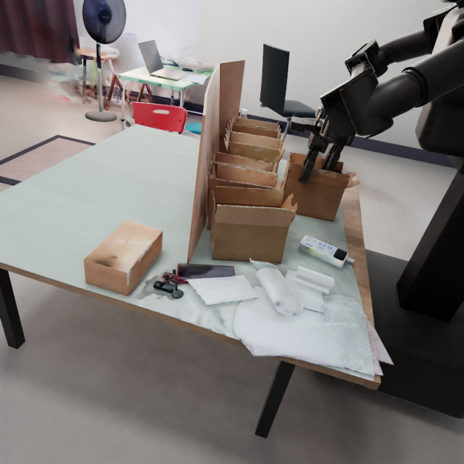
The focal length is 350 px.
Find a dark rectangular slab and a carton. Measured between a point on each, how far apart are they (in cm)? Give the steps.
Dark rectangular slab: at (228, 271), depth ≈ 97.6 cm
Carton: at (248, 220), depth ≈ 95.1 cm
Difference in the image plane ≈ 15.0 cm
Depth difference = 97.6 - 95.1 = 2.5 cm
Total distance = √(difference in the image plane² + depth difference²) = √(15.0² + 2.5²) = 15.2 cm
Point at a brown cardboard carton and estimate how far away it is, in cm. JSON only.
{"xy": [118, 257], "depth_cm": 85.5}
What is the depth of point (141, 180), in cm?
137.2
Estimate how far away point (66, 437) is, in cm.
106.2
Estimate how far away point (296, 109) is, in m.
2.96
